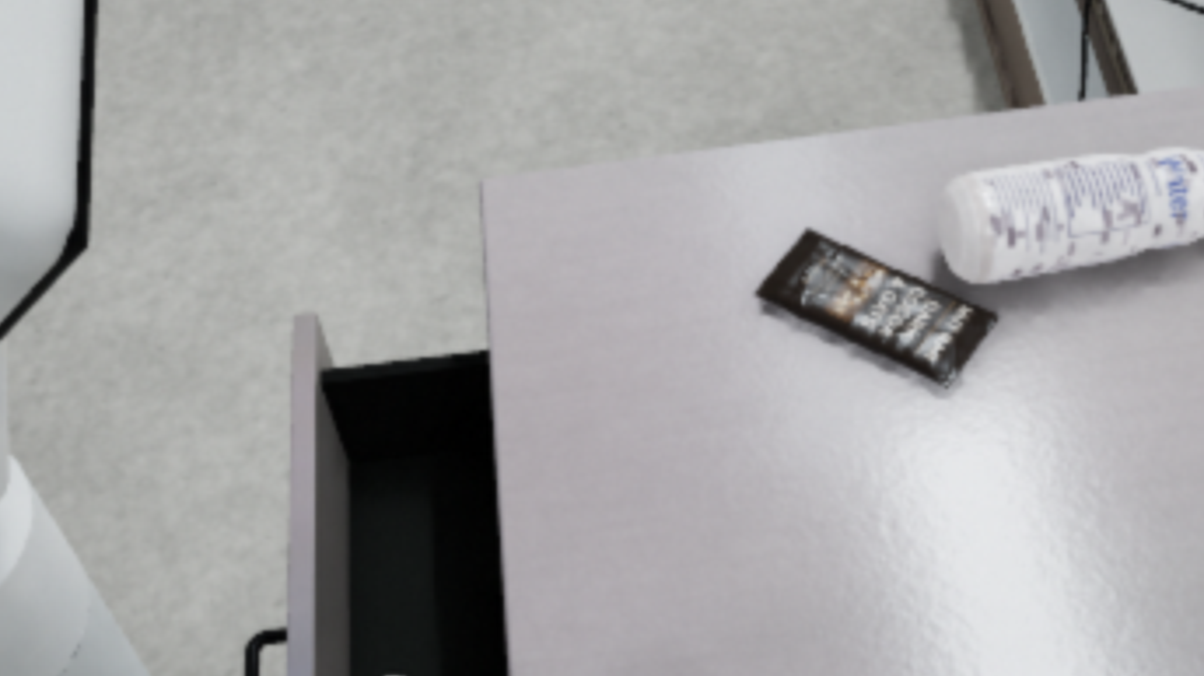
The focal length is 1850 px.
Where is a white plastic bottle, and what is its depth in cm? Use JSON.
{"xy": [1065, 204], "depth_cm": 107.4}
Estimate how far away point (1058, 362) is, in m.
1.09
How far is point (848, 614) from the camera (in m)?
1.01
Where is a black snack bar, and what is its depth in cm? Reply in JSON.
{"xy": [936, 348], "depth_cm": 108.7}
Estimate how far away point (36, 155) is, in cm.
65.8
